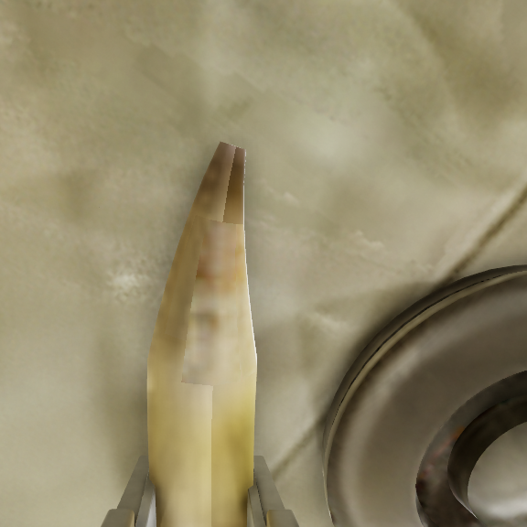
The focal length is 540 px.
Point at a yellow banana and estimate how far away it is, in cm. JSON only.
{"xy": [195, 416], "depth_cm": 15.3}
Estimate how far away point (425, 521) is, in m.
0.192
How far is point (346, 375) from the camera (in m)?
0.193
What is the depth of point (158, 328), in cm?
15.8
